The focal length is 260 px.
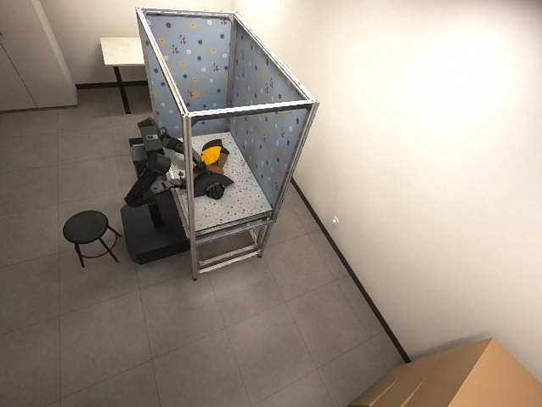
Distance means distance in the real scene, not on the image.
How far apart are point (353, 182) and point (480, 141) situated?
1092 millimetres

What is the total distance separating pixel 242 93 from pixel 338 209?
1.495 meters

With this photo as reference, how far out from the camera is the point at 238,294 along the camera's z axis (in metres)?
2.536

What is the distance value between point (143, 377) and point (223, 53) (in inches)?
106.60

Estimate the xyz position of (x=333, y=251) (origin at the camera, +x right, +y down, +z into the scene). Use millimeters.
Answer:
(716, 547, 3024)

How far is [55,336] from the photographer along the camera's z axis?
82.13 inches

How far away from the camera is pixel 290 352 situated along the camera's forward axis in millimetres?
2305

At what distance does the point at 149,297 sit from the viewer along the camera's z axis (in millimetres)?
2382

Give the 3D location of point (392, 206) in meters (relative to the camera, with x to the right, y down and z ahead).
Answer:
(0.987, 0.022, 2.137)

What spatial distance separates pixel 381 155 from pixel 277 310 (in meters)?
1.679

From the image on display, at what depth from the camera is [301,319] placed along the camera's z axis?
98.24 inches

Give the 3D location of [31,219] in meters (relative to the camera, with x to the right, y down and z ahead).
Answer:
(-2.397, 0.163, 2.642)

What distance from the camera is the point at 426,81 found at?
1.670 metres

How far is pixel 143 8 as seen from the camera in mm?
1817

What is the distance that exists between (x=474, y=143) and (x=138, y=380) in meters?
2.801

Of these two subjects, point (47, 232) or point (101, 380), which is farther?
point (47, 232)

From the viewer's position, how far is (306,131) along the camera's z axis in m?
1.587

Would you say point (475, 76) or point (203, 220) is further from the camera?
point (203, 220)

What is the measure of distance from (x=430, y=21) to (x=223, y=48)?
1.535 meters

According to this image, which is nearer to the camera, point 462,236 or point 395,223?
point 462,236

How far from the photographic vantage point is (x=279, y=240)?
2.991 metres

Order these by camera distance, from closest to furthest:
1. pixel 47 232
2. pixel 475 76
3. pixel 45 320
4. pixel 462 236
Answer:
1. pixel 475 76
2. pixel 462 236
3. pixel 45 320
4. pixel 47 232

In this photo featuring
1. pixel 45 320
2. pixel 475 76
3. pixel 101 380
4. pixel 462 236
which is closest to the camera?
pixel 475 76
